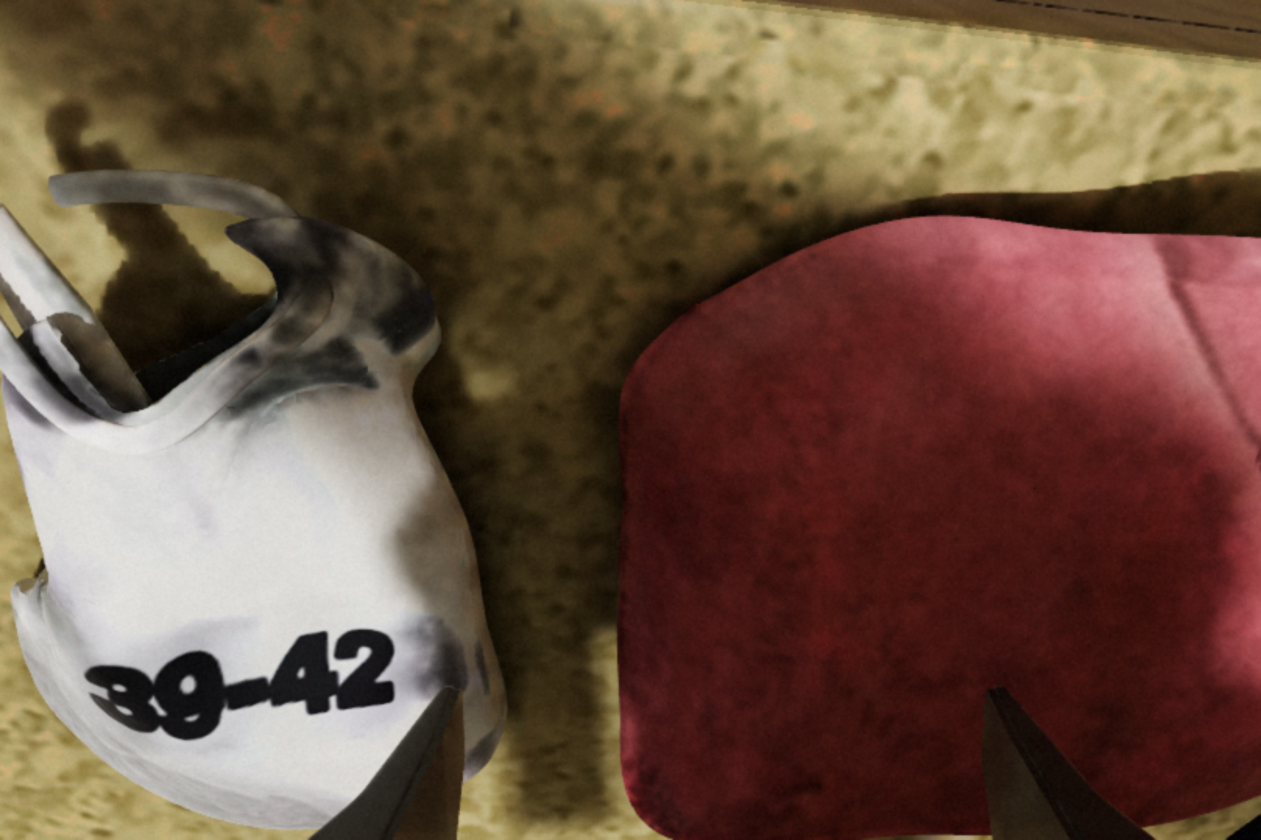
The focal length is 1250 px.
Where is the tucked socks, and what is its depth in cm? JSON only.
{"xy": [222, 544], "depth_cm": 18.0}
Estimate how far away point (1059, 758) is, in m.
0.16
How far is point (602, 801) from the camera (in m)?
0.27
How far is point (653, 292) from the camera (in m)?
0.21
